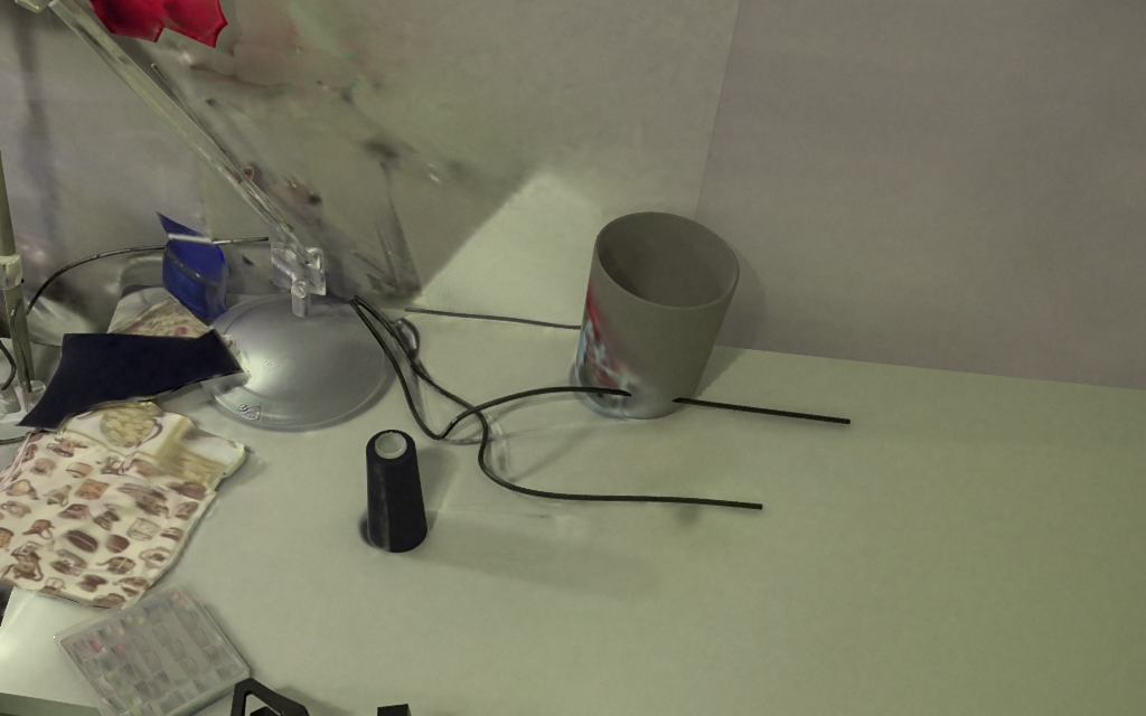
Estimate the distance between the camera and the grey cylindrical container seen at 663,280. Roughly is fine. Spell it out.

Six feet

In this picture, how far from the camera is the cream printed fabric seen at 155,444? Roughly is fine. Spell it out.

Five feet

